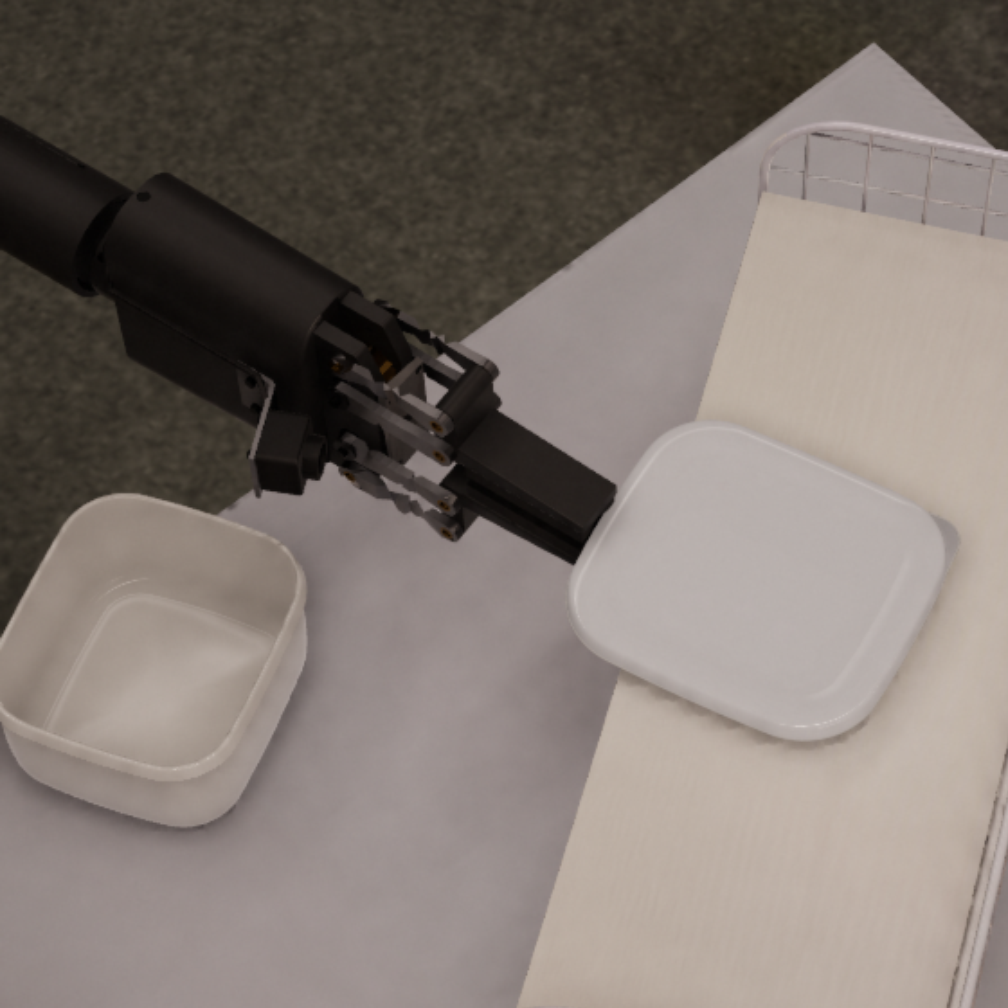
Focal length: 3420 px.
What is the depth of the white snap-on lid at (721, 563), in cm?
130.0
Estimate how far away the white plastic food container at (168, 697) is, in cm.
146.3
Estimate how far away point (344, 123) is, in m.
2.467
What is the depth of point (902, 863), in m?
1.225
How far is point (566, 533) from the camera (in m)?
1.278
